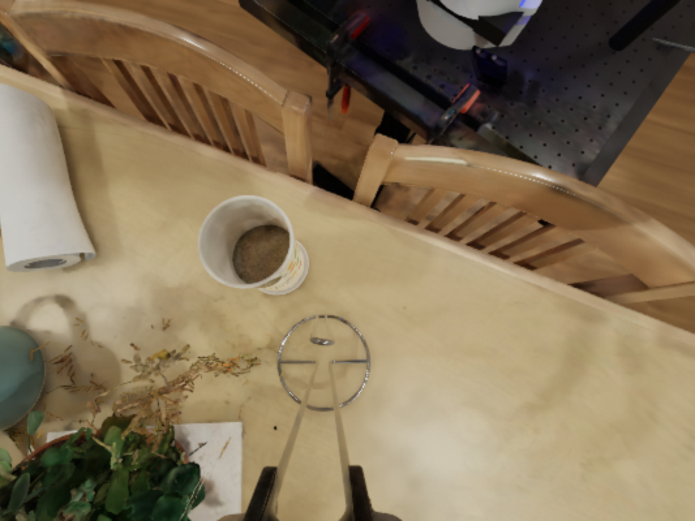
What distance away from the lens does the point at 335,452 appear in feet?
1.29

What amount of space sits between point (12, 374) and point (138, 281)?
7.30 inches

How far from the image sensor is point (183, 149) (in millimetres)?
435

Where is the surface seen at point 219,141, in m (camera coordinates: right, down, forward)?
(-0.260, -0.238, 0.527)

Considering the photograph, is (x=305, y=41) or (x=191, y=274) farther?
(x=305, y=41)

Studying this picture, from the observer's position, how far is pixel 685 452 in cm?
43.9

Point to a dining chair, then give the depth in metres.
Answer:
[543,192], 0.371 metres

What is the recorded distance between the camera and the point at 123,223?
1.341 feet

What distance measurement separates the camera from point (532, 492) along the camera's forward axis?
1.347 ft

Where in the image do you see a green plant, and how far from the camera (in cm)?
(133,474), 22.1 cm

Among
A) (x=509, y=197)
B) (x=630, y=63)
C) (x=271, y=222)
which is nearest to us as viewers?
(x=271, y=222)

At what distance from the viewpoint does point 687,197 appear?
135.8 centimetres

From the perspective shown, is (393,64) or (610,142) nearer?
(393,64)

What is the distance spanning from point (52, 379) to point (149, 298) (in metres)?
0.18

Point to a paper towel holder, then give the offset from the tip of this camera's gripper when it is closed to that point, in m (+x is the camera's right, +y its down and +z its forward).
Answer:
(338, 418), offset (0.010, 0.004, 0.063)

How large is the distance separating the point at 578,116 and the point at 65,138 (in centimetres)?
82.0

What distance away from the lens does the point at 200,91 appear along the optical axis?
426 millimetres

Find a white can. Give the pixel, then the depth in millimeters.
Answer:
(240, 233), 327 millimeters

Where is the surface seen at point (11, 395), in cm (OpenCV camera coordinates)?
(-44.9, 18.0, 32.4)

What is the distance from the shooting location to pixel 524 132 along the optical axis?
1.434 ft

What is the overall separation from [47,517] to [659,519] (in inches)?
28.45
